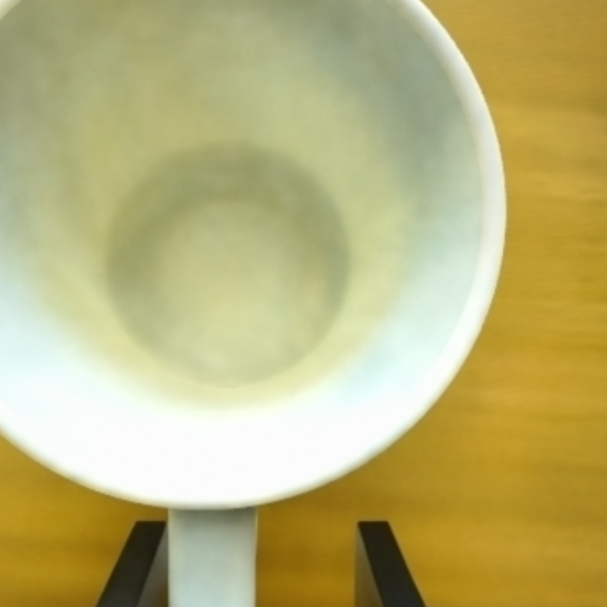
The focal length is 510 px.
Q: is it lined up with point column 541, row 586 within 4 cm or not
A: no
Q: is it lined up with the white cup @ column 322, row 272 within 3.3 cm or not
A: no
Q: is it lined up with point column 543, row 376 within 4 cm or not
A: no
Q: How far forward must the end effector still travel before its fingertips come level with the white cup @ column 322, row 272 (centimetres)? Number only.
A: 5.1
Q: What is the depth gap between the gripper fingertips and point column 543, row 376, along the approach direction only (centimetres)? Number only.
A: 5.6
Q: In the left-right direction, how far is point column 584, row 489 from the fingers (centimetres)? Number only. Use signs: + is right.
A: +10.7
